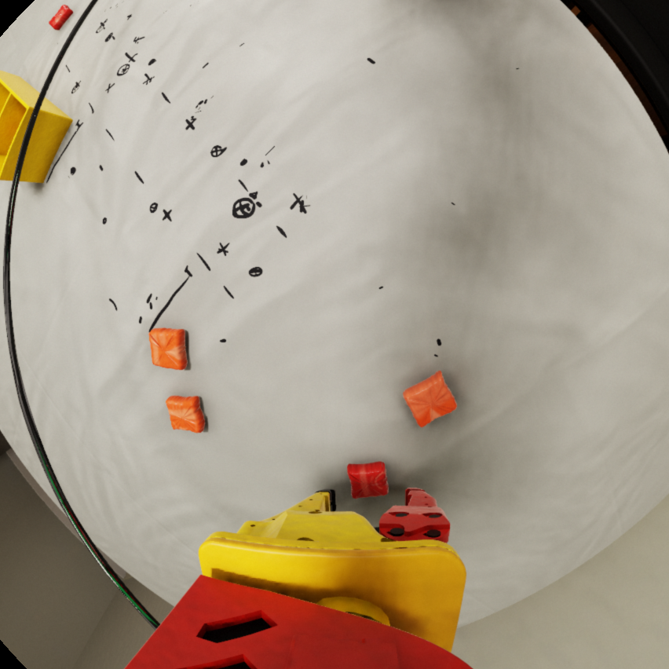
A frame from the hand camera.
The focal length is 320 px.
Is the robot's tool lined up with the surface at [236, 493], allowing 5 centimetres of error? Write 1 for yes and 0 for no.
0
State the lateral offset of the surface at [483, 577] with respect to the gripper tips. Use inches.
right 4.1 inches
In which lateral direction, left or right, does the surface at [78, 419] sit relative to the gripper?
left
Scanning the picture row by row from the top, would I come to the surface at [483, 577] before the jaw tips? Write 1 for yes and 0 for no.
0
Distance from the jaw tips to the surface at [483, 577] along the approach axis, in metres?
0.058 metres
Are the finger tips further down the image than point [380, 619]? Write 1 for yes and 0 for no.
0
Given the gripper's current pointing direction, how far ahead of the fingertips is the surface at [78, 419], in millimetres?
14 millimetres
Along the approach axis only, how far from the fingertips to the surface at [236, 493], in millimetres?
25 millimetres
